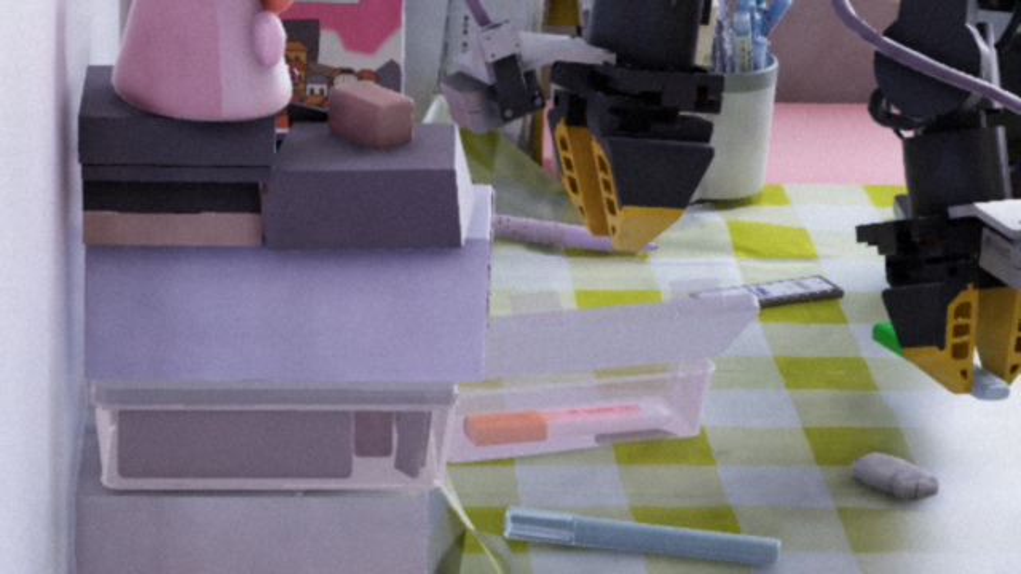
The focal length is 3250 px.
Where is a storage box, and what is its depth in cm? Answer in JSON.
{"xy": [278, 447], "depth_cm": 144.9}
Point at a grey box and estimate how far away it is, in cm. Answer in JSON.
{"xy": [308, 187], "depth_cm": 139.9}
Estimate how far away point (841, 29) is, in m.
2.40
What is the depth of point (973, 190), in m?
1.77
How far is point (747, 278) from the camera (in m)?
2.04
